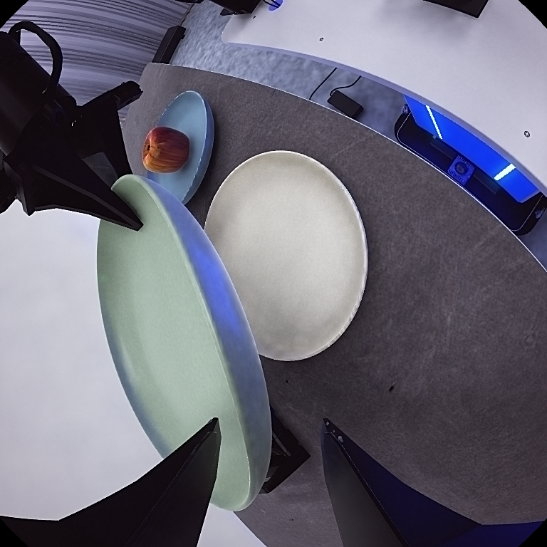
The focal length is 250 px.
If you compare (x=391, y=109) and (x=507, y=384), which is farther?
(x=391, y=109)

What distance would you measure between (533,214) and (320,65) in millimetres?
1110

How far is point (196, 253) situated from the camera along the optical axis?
6.7 centimetres

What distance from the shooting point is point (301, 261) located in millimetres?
235

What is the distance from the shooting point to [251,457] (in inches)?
2.34

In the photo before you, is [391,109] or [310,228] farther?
[391,109]

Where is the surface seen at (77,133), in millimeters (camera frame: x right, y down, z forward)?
(-123, -88, 108)

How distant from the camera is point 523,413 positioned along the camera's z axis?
0.354 ft

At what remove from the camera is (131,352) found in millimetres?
196

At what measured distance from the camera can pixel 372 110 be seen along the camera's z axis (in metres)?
0.83

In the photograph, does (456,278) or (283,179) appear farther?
(283,179)

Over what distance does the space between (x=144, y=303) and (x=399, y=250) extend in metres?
0.19

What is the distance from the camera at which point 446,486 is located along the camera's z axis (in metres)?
0.15

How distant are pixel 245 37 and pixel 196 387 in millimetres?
426

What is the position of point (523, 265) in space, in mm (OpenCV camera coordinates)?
(174, -6, 114)

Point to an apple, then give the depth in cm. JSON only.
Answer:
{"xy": [167, 150], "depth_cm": 30.3}

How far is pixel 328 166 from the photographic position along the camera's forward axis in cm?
20.9

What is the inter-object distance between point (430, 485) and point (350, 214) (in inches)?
11.19
